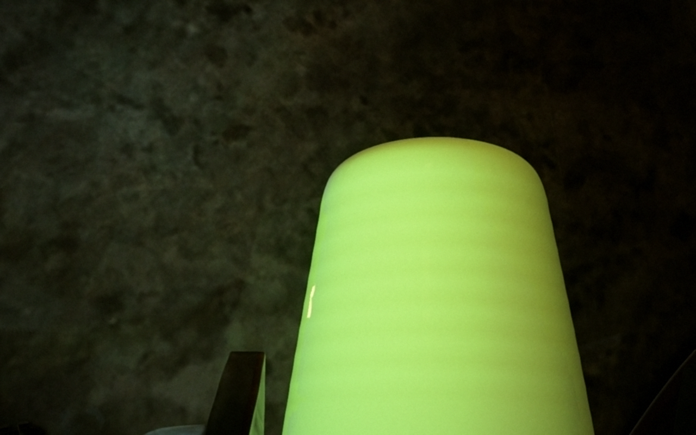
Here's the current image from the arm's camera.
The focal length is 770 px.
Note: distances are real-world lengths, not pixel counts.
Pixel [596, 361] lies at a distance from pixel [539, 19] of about 4.7 inches.
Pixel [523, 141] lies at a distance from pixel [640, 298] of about 2.7 inches.
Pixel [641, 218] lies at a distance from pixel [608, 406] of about 2.7 inches.
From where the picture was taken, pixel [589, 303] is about 10.1 inches away.
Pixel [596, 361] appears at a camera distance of 10.0 inches.
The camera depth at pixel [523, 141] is 10.1 inches.
